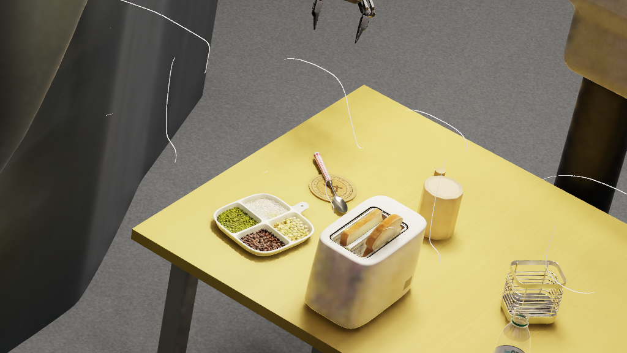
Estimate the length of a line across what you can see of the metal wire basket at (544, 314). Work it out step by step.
Physical span ≈ 12.2 cm
Edges: (531, 323), (535, 260)
Span in the image = √((535 − 531)² + (323 − 260)²) = 63 px
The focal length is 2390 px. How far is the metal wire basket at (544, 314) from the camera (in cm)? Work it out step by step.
Distance from the camera = focal length × physical span ÷ span in the image = 2390 × 12.2 ÷ 63 = 462.8 cm
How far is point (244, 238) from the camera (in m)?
4.693
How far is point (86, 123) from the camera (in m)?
5.260
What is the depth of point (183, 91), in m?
6.273
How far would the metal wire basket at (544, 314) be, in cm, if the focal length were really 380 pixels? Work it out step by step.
Distance from the camera = focal length × physical span ÷ span in the image = 380 × 12.2 ÷ 63 = 73.6 cm
